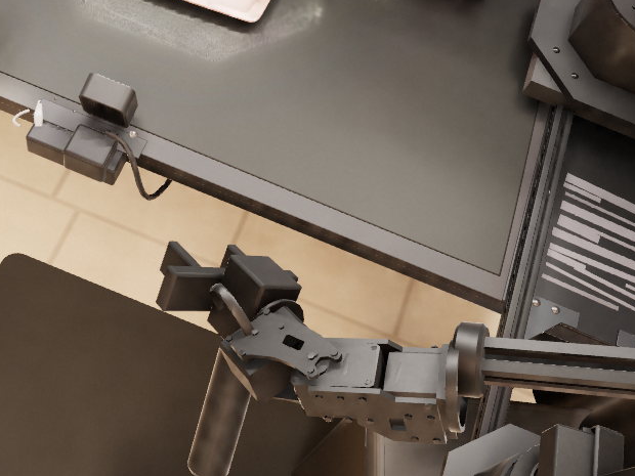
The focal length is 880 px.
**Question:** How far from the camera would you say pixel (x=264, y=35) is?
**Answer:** roughly 0.930 m

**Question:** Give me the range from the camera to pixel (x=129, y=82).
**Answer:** roughly 0.865 m

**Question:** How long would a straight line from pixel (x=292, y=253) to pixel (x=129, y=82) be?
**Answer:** roughly 0.849 m

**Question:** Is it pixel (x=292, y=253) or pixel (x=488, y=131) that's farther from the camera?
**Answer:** pixel (x=292, y=253)

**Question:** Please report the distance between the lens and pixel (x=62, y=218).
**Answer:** roughly 1.605 m

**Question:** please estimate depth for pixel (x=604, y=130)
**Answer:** roughly 0.977 m

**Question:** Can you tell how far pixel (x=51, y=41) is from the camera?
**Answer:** roughly 0.866 m

